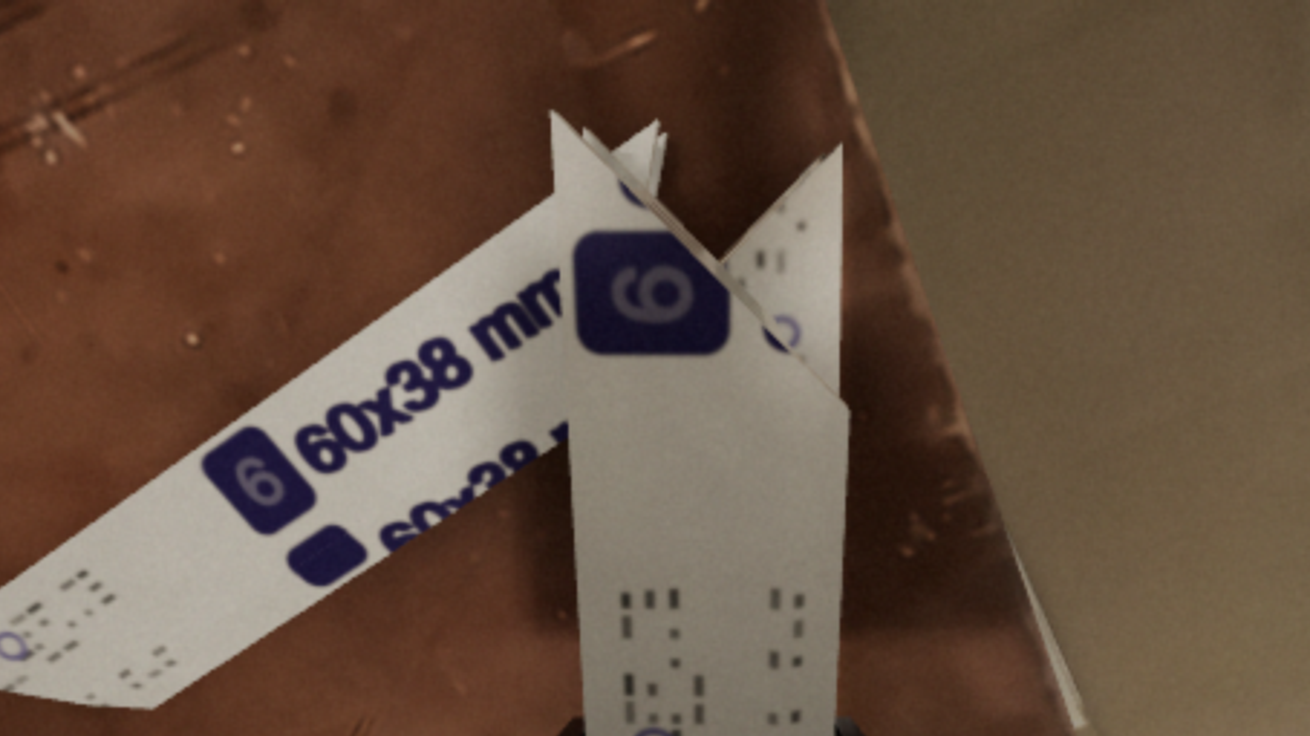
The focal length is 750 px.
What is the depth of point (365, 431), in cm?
21.0
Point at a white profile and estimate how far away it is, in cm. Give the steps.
Position in the image: (743, 636)
Endpoints: (571, 459), (848, 444)
Span in the image = sqrt((848 - 571)**2 + (459 - 444)**2) = 277 px
True span ~ 5.5 cm
Distance = focal length * true span / span in the image = 750 * 5.5 / 277 = 14.9 cm
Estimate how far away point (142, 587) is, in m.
0.223
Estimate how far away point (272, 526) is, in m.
0.218
